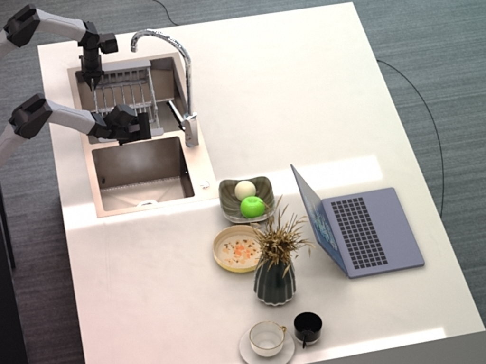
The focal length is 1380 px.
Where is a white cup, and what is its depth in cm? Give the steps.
Position in the image: (265, 336)
Endpoints: (261, 355), (270, 321)
Apparent size = √((270 - 261)² + (355 - 321)²) = 35 px
Actual size ≈ 10.7 cm
Depth = focal length · actual size / apparent size = 1380 · 10.7 / 35 = 421.9 cm
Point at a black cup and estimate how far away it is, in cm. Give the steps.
Position in the image: (311, 323)
Endpoints: (299, 313), (316, 341)
Apparent size = √((316 - 299)² + (341 - 313)²) = 33 px
Actual size ≈ 9.6 cm
Depth = focal length · actual size / apparent size = 1380 · 9.6 / 33 = 401.5 cm
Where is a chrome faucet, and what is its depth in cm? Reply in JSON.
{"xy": [186, 125], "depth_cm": 464.5}
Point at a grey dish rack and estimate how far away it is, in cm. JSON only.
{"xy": [118, 67], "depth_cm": 498.9}
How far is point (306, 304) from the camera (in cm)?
423.9
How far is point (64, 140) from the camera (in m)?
4.739
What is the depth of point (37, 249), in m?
5.453
